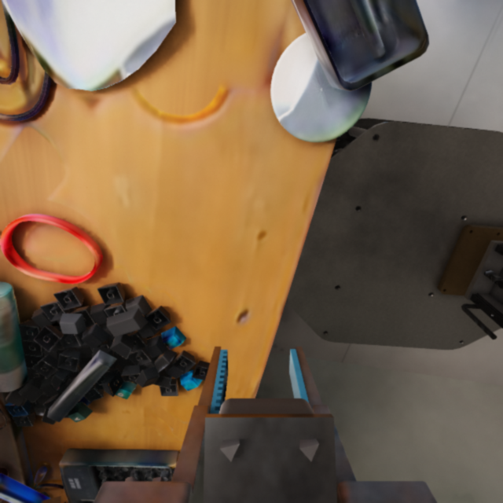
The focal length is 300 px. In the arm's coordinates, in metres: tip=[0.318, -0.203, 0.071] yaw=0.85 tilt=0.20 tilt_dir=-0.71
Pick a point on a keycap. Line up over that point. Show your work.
Keycap: pixel (122, 343)
Spot straight below the gripper: (255, 270)
Offset right in the image ≈ -0.119 m
Offset up in the image ≈ -0.060 m
Image right, in the arm's axes = (cos(yaw), sin(yaw)) = (cos(0.85), sin(0.85)) = (0.660, 0.751)
Image up, in the arm's axes = (-sin(yaw), cos(yaw)) = (-0.751, 0.660)
Move = offset right × image right + offset up × image up = -0.119 × (0.660, 0.751) + (-0.060) × (-0.751, 0.660) = (-0.033, -0.129) m
Goal = tip + move = (0.318, -0.203) + (-0.033, -0.129) = (0.285, -0.332) m
Distance to move = √((-0.033)² + (-0.129)²) = 0.133 m
Lined up to begin with (within 0.02 m)? 0.133 ≥ 0.02, so no
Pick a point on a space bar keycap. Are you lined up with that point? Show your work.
Space bar keycap: pixel (81, 384)
Spot straight below the gripper: (255, 270)
Offset right in the image ≈ -0.164 m
Offset up in the image ≈ -0.106 m
Image right, in the arm's axes = (cos(yaw), sin(yaw)) = (cos(0.85), sin(0.85)) = (0.660, 0.751)
Image up, in the arm's axes = (-sin(yaw), cos(yaw)) = (-0.751, 0.660)
Move = offset right × image right + offset up × image up = -0.164 × (0.660, 0.751) + (-0.106) × (-0.751, 0.660) = (-0.029, -0.193) m
Goal = tip + move = (0.318, -0.203) + (-0.029, -0.193) = (0.289, -0.396) m
Distance to move = √((-0.029)² + (-0.193)²) = 0.195 m
Lined up (within 0.02 m)? 0.195 ≥ 0.02, so no
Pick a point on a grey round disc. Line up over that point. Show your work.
Grey round disc: pixel (298, 93)
Spot straight below the gripper: (255, 270)
Offset right in the image ≈ 0.028 m
Offset up in the image ≈ 0.138 m
Image right, in the arm's axes = (cos(yaw), sin(yaw)) = (cos(0.85), sin(0.85)) = (0.660, 0.751)
Image up, in the arm's axes = (-sin(yaw), cos(yaw)) = (-0.751, 0.660)
Move = offset right × image right + offset up × image up = 0.028 × (0.660, 0.751) + 0.138 × (-0.751, 0.660) = (-0.085, 0.112) m
Goal = tip + move = (0.318, -0.203) + (-0.085, 0.112) = (0.233, -0.091) m
Distance to move = √((-0.085)² + 0.112²) = 0.141 m
Lined up to begin with (within 0.02 m)? 0.141 ≥ 0.02, so no
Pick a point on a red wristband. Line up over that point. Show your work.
Red wristband: pixel (8, 229)
Spot straight below the gripper: (255, 270)
Offset right in the image ≈ -0.193 m
Offset up in the image ≈ 0.044 m
Image right, in the arm's axes = (cos(yaw), sin(yaw)) = (cos(0.85), sin(0.85)) = (0.660, 0.751)
Image up, in the arm's axes = (-sin(yaw), cos(yaw)) = (-0.751, 0.660)
Move = offset right × image right + offset up × image up = -0.193 × (0.660, 0.751) + 0.044 × (-0.751, 0.660) = (-0.160, -0.116) m
Goal = tip + move = (0.318, -0.203) + (-0.160, -0.116) = (0.158, -0.319) m
Distance to move = √((-0.160)² + (-0.116)²) = 0.198 m
Lined up to begin with (within 0.02 m)? 0.198 ≥ 0.02, so no
